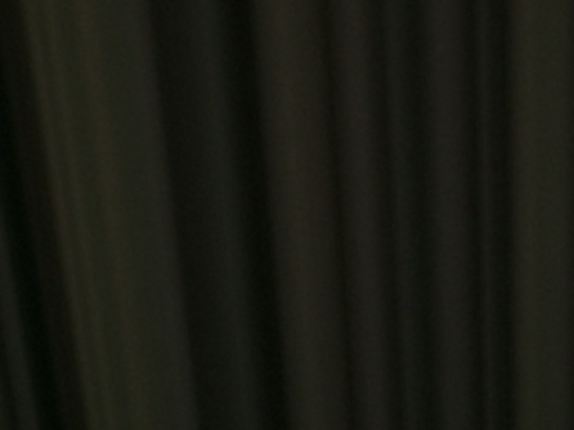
**Work out how far pixel <367, 394> is from the camera's viewpoint.**
4.3ft

**What's the distance to pixel <480, 364> from the camera position?**
4.1ft

**I'm checking: pixel <555, 187> further than 2.8ft from the camera? Yes or no?**
yes

**I need the actual distance from pixel <482, 192> to pixel <480, 364>, not the on-screen one.**
0.4ft

**What is the depth value of pixel <482, 192>?**
3.9ft

